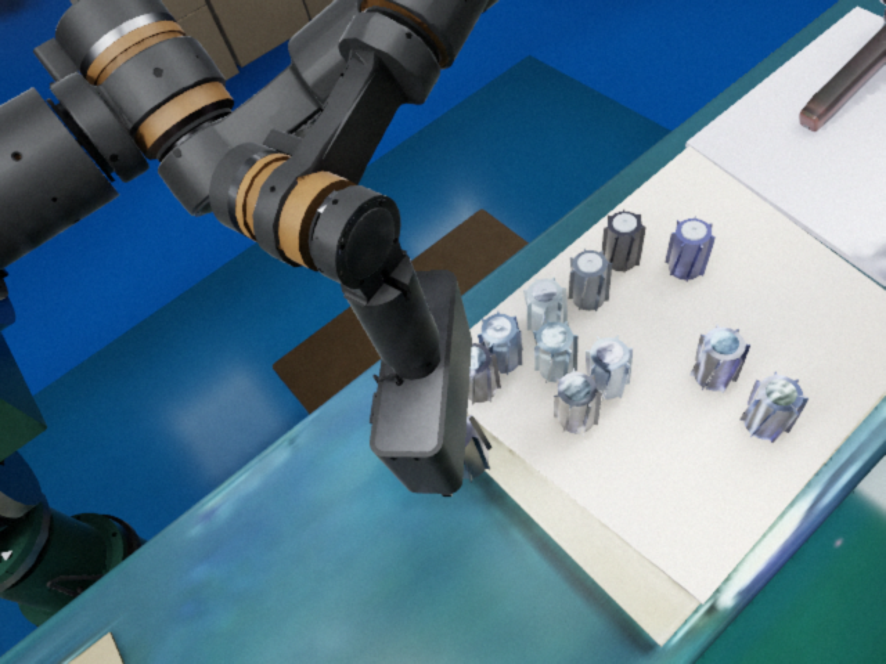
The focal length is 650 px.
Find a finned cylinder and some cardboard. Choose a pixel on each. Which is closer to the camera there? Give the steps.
Finned cylinder: pixel (684, 262), depth ~ 77.0 cm
Cardboard: pixel (602, 563), depth ~ 64.2 cm
Depths: 64.2 < 77.0
Answer: cardboard
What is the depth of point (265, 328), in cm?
184.1
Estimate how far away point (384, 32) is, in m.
0.333
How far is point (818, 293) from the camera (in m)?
0.757
